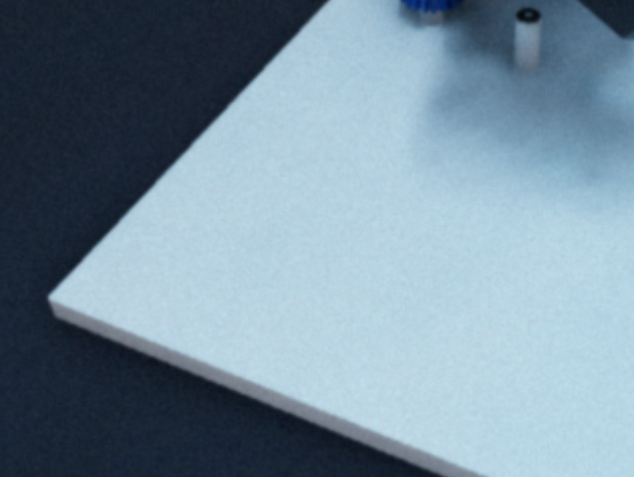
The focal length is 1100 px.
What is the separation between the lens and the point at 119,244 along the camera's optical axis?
0.989 ft

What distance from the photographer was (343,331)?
0.894ft

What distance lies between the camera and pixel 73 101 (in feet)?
1.18

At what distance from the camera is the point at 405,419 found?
25.2cm

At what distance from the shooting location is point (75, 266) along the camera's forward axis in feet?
1.01

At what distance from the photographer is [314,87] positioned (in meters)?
0.34

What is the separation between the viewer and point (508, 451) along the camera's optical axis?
244 millimetres

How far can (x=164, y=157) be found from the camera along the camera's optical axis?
33.6 centimetres

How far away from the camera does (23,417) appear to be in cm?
27.3

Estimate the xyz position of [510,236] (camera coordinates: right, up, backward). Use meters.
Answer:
(0.052, 0.001, -0.290)
